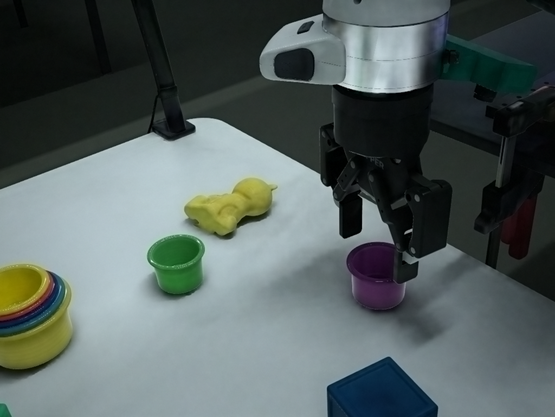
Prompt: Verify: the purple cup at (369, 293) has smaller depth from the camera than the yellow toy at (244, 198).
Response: yes

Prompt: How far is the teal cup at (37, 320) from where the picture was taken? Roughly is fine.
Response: 20 inches

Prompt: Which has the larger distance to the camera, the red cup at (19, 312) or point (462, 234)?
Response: point (462, 234)

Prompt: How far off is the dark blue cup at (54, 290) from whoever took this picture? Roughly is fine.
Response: 21 inches

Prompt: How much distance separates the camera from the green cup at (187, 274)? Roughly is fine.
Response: 24 inches

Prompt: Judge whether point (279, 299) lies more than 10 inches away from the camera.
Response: yes

